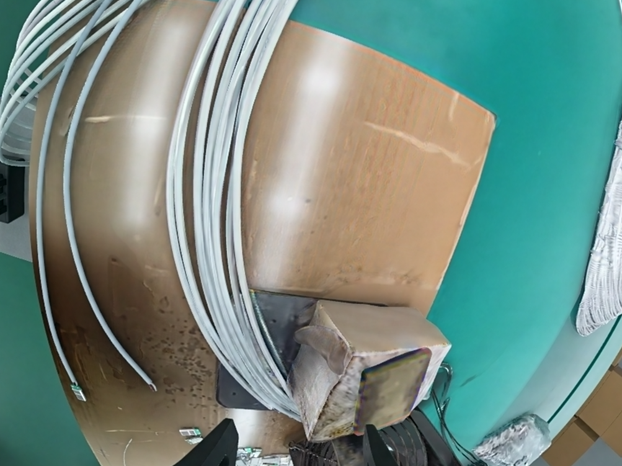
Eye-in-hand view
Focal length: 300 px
distance from fingertips to the brown rectangular slab @ (x=375, y=398) ... 5.6 centimetres.
closer object to fingertips the beige block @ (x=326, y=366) vs point (x=223, y=406) ... The beige block.
point (x=380, y=209) up/down from approach axis (gripper frame) ... Up: 6.6 centimetres.
end effector to point (x=212, y=219) axial ... 6.0 centimetres.
